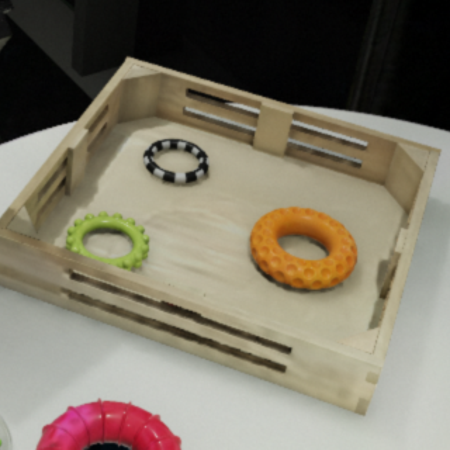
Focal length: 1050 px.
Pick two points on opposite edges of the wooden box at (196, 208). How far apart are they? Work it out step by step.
Real span ≈ 30.1 cm
Opposite edges: (49, 156), (404, 283)
Span in pixels = √((404 - 49)² + (283 - 156)²) = 377 px
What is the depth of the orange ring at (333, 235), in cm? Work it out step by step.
Real span ≈ 8.8 cm
Opposite edges: (250, 248), (357, 248)
Span in pixels = 357 - 250 = 107 px
Distance = focal length × real span / span in pixels = 1050 × 8.8 / 107 = 86.4 cm
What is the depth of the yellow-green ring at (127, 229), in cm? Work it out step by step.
Real span ≈ 6.6 cm
Opposite edges: (74, 225), (148, 250)
Span in pixels = √((148 - 74)² + (250 - 225)²) = 78 px
Distance = focal length × real span / span in pixels = 1050 × 6.6 / 78 = 88.8 cm
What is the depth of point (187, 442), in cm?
71.8
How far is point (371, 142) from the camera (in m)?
0.95
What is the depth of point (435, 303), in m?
0.85
